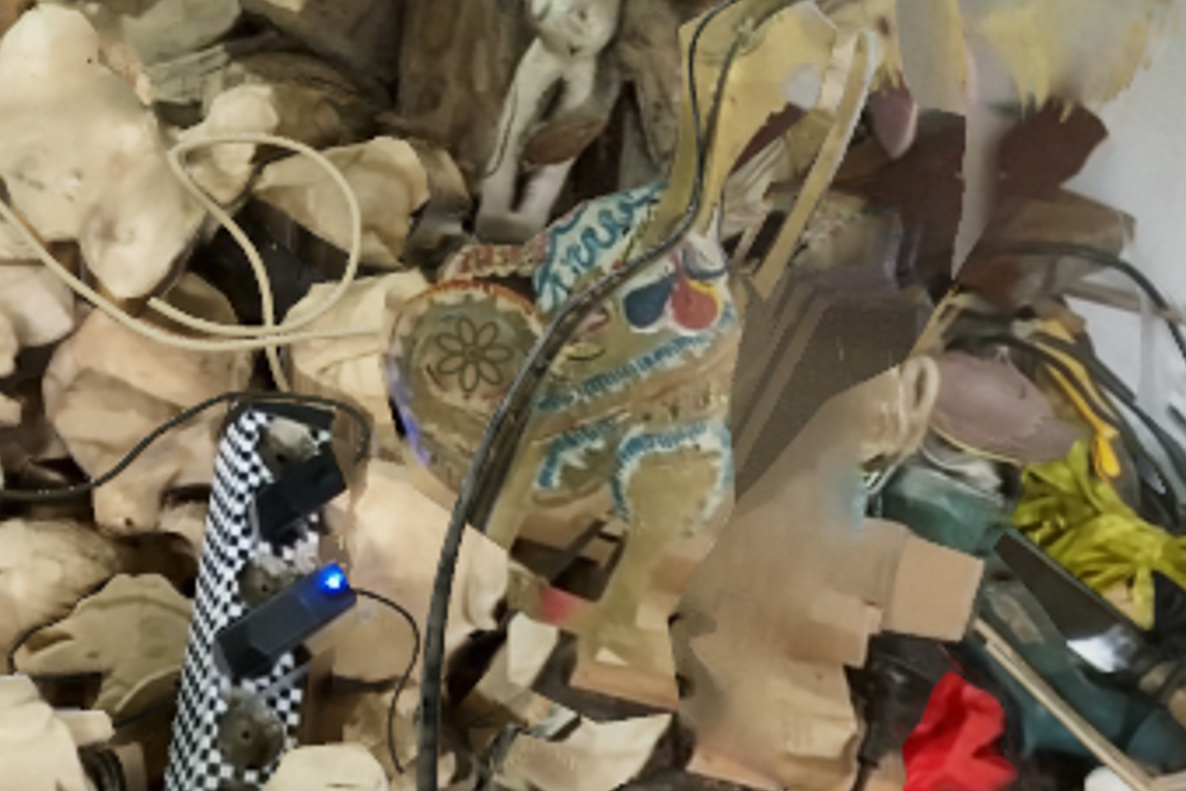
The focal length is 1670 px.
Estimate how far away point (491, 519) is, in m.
0.704
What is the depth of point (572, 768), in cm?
98.6
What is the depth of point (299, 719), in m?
0.874
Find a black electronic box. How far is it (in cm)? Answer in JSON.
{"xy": [313, 603], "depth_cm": 84.5}
